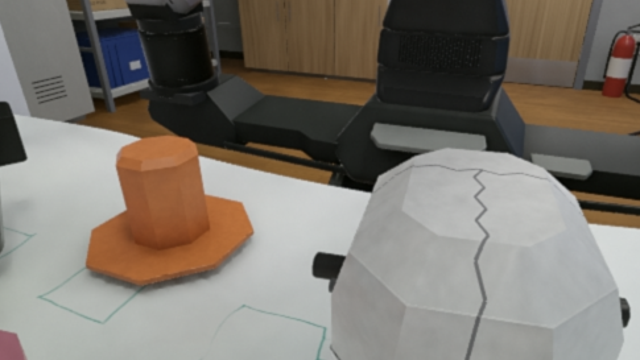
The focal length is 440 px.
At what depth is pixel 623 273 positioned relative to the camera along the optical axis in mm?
271

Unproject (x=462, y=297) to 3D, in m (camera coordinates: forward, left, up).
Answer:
(0.104, -0.035, -0.028)

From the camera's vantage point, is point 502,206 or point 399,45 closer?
point 502,206

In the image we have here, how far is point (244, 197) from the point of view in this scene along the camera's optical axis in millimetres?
383

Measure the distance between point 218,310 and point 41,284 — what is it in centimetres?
11.6

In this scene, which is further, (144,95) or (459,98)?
(144,95)

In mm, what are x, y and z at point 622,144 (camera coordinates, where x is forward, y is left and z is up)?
(474, -345, 41)

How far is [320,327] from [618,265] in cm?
20.4

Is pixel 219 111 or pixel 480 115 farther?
pixel 219 111

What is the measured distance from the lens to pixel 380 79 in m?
0.509

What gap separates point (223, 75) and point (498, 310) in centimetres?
60.4

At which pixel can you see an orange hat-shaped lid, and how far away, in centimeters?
[165, 176], 28.0 centimeters

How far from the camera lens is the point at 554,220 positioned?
0.378ft

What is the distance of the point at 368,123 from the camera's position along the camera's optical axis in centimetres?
50.8

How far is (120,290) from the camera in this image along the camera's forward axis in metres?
0.279

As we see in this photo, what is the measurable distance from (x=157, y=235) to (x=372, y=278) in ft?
0.696

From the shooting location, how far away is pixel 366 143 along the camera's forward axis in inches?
20.09

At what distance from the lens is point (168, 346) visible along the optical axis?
0.237 meters

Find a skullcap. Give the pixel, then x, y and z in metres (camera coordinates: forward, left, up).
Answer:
[507, 325], at (0.100, -0.044, -0.034)
